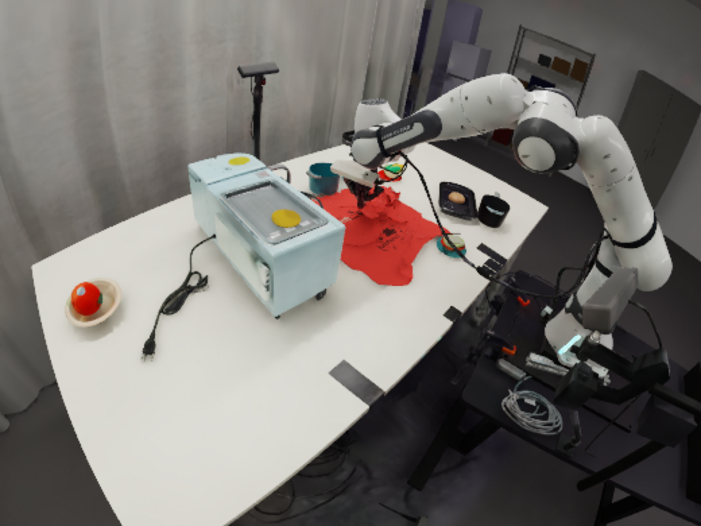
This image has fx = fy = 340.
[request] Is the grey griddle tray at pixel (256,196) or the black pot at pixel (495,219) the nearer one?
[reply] Looks like the grey griddle tray.
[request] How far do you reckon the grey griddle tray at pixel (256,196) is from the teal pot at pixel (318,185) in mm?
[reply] My estimate is 410 millimetres.
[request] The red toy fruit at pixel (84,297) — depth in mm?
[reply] Its depth is about 620 millimetres.
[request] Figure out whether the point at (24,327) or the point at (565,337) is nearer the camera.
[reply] The point at (565,337) sits closer.
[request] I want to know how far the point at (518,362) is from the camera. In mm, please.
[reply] Its depth is about 770 millimetres.
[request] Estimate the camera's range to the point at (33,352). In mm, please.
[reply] Looks like 1018 millimetres.
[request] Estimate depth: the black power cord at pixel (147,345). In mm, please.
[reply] I'd say 628 millimetres.
